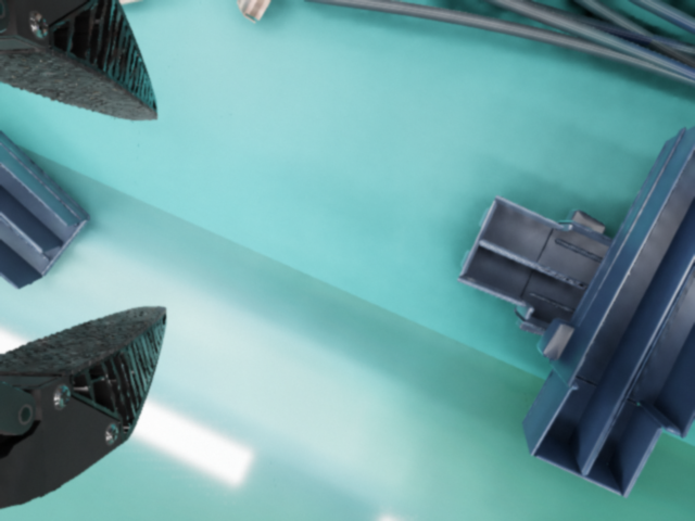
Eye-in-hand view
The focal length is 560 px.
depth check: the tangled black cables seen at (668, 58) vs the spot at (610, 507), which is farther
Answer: The spot at (610, 507).
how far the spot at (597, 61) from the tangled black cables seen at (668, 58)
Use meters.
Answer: 0.028 m.
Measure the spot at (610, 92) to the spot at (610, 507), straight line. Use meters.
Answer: 0.188 m.
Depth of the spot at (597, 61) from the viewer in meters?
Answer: 0.243 m.
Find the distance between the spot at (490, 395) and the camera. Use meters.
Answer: 0.262 m.
